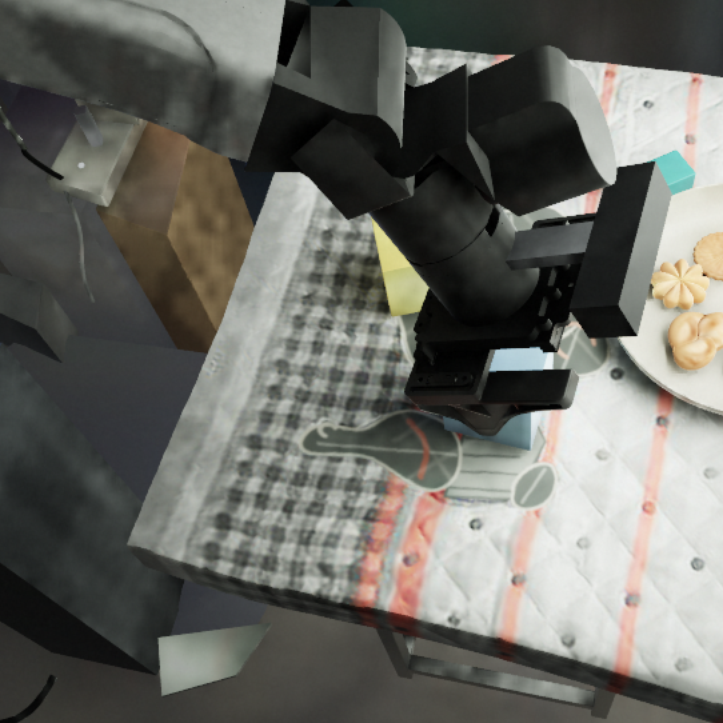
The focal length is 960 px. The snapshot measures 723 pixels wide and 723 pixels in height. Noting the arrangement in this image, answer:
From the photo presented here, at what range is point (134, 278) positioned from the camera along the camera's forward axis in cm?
135.2

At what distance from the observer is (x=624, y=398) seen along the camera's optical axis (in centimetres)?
65.2

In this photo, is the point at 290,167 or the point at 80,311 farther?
the point at 80,311

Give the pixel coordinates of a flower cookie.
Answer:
(684,287)

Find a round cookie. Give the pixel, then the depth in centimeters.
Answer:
(719, 254), 69.2 centimeters

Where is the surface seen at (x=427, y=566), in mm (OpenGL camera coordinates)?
(42, -131, -611)

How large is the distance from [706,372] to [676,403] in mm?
30

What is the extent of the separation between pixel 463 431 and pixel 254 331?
18.2 centimetres

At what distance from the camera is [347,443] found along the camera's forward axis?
2.183ft

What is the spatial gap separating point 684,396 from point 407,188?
11.12 inches

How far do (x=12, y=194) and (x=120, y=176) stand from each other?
14.7 cm

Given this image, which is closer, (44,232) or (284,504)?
(284,504)

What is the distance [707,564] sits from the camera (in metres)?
0.59

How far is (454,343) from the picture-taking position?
1.756ft

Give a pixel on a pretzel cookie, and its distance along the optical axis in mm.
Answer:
[706,340], 644 mm

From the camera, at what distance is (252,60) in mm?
392

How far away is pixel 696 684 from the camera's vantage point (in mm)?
552

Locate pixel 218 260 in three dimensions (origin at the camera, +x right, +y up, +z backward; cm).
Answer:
(-20.1, 14.2, -134.8)

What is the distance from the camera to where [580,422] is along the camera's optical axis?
2.120 feet

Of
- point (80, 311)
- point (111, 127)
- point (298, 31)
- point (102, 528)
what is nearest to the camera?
point (298, 31)
